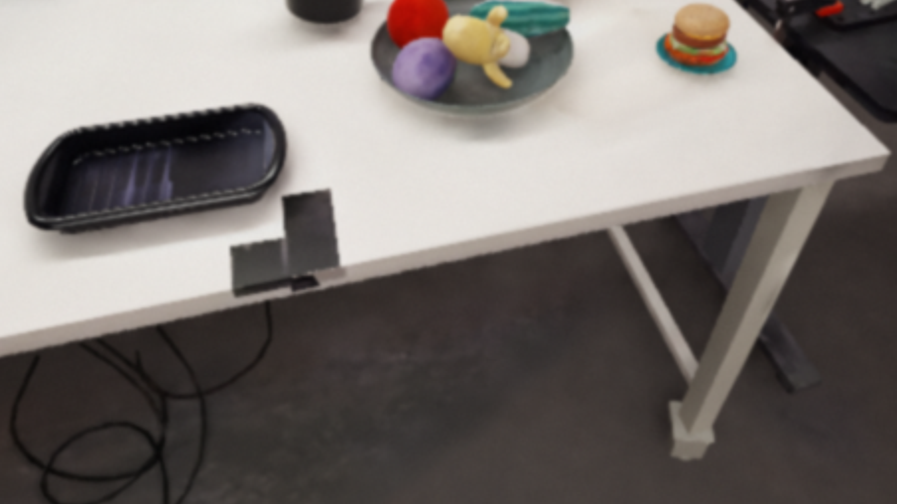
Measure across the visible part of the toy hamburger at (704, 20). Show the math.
True size: about 6.5 cm
Endpoints: (675, 20), (730, 20)
Apparent size = 730 - 675 = 55 px
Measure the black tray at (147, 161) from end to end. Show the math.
True size: about 25.5 cm
Endpoints: (24, 189), (287, 145)
Apparent size = sqrt((287 - 24)^2 + (189 - 145)^2) = 267 px
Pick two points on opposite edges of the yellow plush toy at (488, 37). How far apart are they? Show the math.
True size: about 7.1 cm
Endpoints: (473, 63), (506, 11)
Apparent size = sqrt((506 - 473)^2 + (63 - 11)^2) = 62 px
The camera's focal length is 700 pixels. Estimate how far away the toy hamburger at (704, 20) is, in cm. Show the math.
Distance from the camera = focal length * true size / apparent size = 700 * 6.5 / 55 = 82.7 cm
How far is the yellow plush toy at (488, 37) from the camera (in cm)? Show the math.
Distance from the camera = focal length * true size / apparent size = 700 * 7.1 / 62 = 80.2 cm
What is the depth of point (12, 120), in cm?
81.5
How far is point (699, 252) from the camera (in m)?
1.55
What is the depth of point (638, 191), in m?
0.73
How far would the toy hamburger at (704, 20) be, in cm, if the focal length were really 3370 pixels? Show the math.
Distance from the camera = focal length * true size / apparent size = 3370 * 6.5 / 55 = 398.3 cm
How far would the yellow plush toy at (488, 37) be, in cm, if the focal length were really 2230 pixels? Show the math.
Distance from the camera = focal length * true size / apparent size = 2230 * 7.1 / 62 = 255.4 cm
